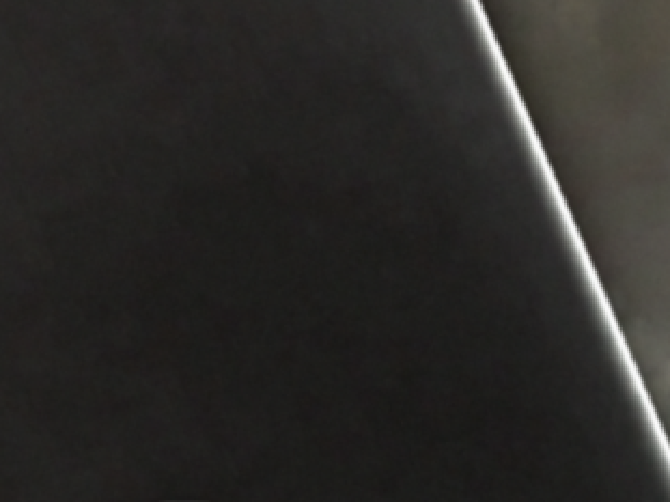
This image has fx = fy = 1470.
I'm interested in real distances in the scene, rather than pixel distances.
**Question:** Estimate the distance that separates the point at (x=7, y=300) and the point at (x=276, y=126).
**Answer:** Approx. 26 mm

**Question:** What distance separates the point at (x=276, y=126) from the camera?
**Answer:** Approx. 122 mm

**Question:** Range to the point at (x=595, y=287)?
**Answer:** Approx. 130 mm

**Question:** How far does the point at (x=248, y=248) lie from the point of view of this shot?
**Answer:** Approx. 125 mm

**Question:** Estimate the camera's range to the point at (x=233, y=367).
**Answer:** Approx. 128 mm

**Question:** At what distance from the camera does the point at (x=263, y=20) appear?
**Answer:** Approx. 119 mm

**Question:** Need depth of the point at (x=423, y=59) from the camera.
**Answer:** Approx. 121 mm

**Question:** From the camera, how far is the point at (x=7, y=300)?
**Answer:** Approx. 123 mm

